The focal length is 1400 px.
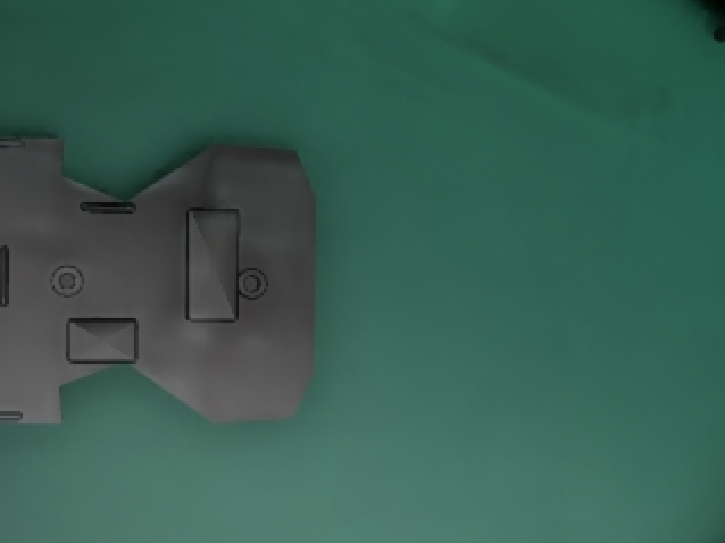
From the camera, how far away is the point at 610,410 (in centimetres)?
24.9

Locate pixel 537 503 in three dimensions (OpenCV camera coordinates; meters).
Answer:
(0.031, 0.041, 0.246)

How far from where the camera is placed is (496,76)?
0.25 meters

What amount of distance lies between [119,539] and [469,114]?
0.09 meters

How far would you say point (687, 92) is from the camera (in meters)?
0.25

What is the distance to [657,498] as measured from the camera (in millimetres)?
250

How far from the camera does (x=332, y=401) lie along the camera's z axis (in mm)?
239

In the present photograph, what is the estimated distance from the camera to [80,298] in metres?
0.23

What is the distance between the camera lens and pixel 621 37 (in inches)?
9.86

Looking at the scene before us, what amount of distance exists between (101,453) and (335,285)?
49 mm

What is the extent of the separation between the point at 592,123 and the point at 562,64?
12 millimetres

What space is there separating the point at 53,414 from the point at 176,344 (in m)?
0.02

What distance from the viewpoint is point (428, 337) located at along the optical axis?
0.24 m

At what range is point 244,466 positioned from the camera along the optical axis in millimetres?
236

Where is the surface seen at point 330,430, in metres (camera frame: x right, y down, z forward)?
(-0.005, 0.027, 0.239)

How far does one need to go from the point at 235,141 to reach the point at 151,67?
19mm

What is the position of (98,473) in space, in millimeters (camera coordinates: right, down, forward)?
(-44, 34, 231)
